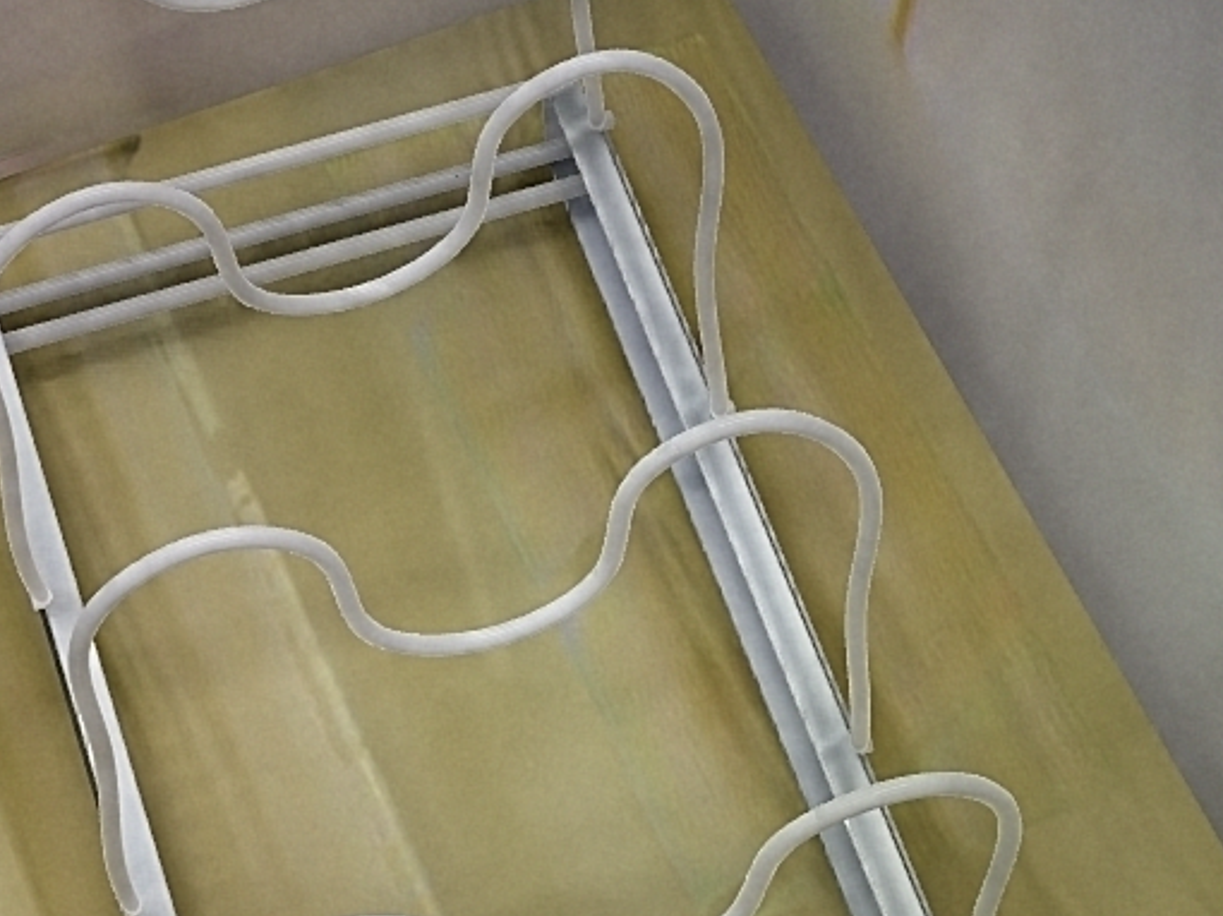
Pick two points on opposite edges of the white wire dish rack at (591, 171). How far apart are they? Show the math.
Real size ≈ 16.2 cm
Opposite edges: (50, 646), (824, 422)
Size in pixels = √((824 − 50)² + (646 − 422)²) = 806 px
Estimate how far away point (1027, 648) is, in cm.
89.2
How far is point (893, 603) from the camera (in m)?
0.900
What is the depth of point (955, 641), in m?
0.894
